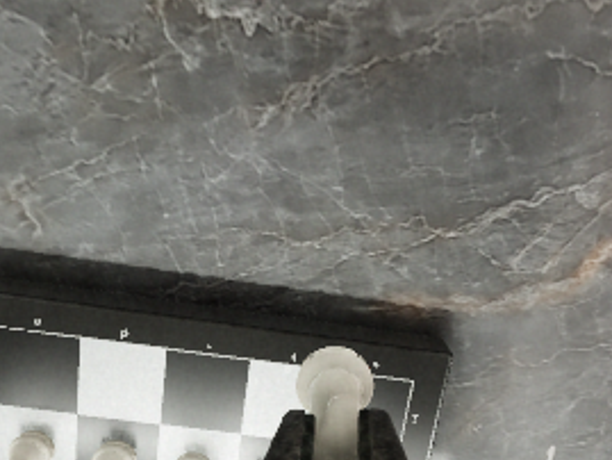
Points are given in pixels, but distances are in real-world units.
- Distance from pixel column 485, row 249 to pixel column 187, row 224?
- 11.9 cm
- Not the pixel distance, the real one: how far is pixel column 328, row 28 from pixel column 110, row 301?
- 13.0 cm
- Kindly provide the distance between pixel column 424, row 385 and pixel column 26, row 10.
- 19.9 cm
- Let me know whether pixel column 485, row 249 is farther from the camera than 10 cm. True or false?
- True
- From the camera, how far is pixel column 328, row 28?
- 18.4 cm
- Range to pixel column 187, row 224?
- 19.7 cm
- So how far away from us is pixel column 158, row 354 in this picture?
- 18.7 cm
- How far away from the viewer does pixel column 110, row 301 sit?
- 19.1 cm
